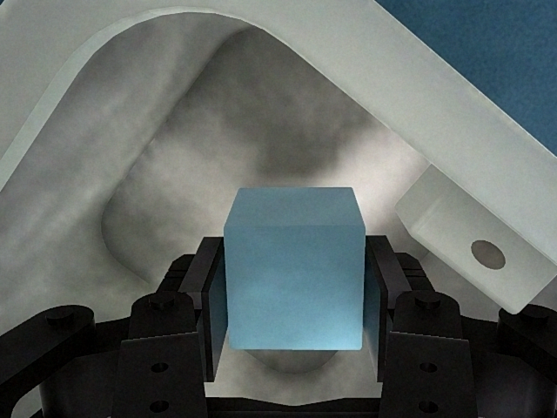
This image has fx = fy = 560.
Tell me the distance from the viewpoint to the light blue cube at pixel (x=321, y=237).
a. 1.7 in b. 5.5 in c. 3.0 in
b
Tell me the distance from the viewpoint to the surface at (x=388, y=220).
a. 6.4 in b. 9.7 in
b
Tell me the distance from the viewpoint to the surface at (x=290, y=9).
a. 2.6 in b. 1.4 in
a
